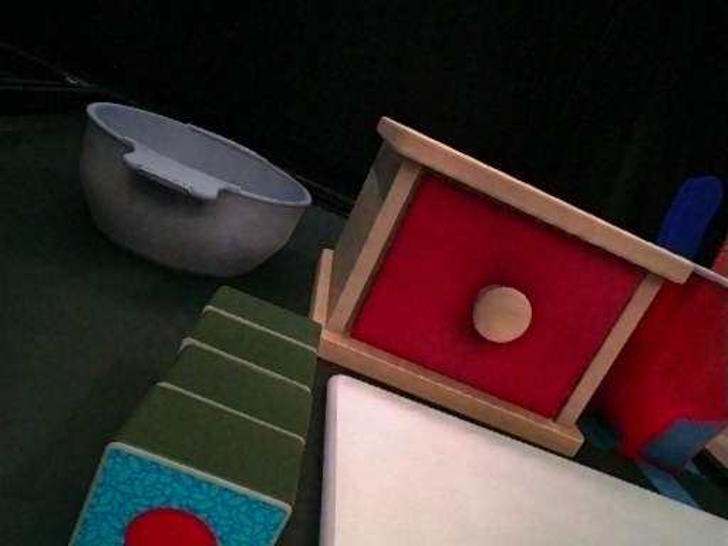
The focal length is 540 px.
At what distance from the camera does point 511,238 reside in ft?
0.798

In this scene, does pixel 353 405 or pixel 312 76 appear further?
pixel 312 76

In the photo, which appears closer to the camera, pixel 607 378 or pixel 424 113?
pixel 607 378

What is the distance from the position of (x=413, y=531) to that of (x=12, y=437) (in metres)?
0.111

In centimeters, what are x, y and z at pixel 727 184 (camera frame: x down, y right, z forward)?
(-9.4, 38.4, 57.5)

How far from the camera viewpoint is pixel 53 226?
0.836 feet

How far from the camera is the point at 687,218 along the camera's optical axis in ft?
1.091

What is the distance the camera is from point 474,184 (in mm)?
227

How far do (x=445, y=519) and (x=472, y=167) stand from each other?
13.4 centimetres

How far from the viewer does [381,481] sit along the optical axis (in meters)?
0.175

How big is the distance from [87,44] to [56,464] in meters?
0.508

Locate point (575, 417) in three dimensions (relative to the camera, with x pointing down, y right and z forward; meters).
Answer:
(0.072, 0.105, 0.272)

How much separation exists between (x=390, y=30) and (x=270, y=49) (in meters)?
0.117

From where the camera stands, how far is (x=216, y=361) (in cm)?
13.9

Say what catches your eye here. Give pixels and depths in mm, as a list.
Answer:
- wooden box (533, 326): 256 mm
- blue utensil (690, 222): 334 mm
- dark green block (300, 373): 152 mm

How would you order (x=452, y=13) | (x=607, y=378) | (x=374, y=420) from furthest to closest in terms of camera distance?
(x=452, y=13) → (x=607, y=378) → (x=374, y=420)

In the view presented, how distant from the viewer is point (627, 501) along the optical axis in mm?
238

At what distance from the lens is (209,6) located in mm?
516
